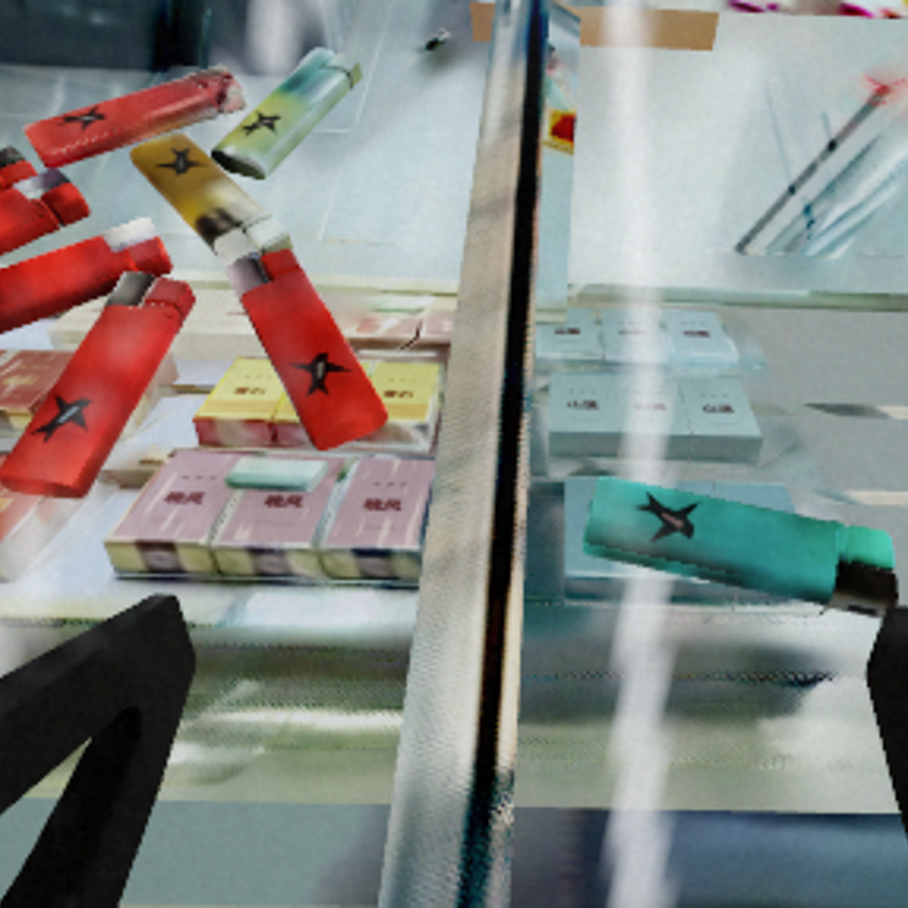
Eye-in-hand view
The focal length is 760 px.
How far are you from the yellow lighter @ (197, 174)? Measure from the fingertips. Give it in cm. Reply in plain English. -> 25 centimeters in a straight line.
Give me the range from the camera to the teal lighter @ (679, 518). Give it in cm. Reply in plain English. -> Roughly 20 centimeters.
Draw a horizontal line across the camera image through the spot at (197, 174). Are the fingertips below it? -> Yes.
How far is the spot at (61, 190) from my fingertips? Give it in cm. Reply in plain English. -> The gap is 26 centimeters.
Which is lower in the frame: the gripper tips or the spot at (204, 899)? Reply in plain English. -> In the frame, the spot at (204, 899) appears lower than the gripper tips.
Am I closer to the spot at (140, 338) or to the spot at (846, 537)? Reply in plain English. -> Closest is the spot at (846, 537).
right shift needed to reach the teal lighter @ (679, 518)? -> yes
